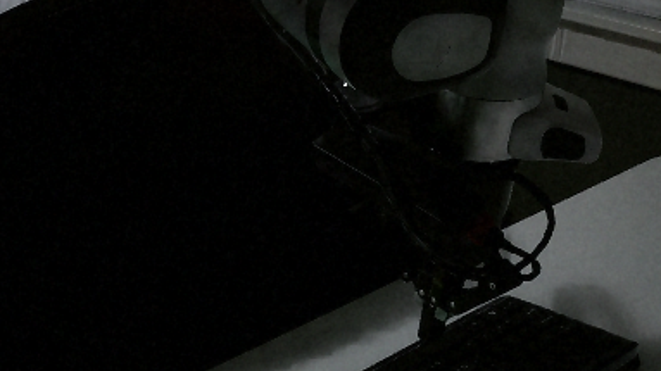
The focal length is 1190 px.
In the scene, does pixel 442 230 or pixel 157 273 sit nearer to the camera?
pixel 442 230

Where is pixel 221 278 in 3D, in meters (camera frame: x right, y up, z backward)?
(-0.091, -0.078, -0.985)

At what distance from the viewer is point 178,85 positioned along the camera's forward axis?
37.11 inches

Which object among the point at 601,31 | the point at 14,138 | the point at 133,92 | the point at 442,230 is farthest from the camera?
the point at 601,31

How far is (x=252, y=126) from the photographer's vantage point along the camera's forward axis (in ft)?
3.307

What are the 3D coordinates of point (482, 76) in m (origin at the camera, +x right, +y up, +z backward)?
(0.098, 0.071, -0.776)

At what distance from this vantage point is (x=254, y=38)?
996 millimetres

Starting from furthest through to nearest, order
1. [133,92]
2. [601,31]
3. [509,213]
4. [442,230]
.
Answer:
[509,213] → [601,31] → [133,92] → [442,230]

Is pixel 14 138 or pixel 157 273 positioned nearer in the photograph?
pixel 14 138

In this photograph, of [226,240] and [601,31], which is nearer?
[226,240]

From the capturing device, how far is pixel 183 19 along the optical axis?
0.943 meters

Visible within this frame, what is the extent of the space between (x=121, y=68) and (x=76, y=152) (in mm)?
74

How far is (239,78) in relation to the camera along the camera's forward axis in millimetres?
986

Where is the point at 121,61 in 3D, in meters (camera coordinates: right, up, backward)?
(-0.160, 0.095, -0.907)

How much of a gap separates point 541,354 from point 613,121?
667 millimetres

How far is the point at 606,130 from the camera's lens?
154.2 cm

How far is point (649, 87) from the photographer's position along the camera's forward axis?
4.795 feet

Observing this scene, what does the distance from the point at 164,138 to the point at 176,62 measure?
2.40 inches

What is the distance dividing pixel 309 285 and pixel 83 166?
24.2cm

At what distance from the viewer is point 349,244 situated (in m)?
1.068

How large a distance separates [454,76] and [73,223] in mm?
331

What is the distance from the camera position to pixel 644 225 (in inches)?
46.92

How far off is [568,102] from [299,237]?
0.302 metres
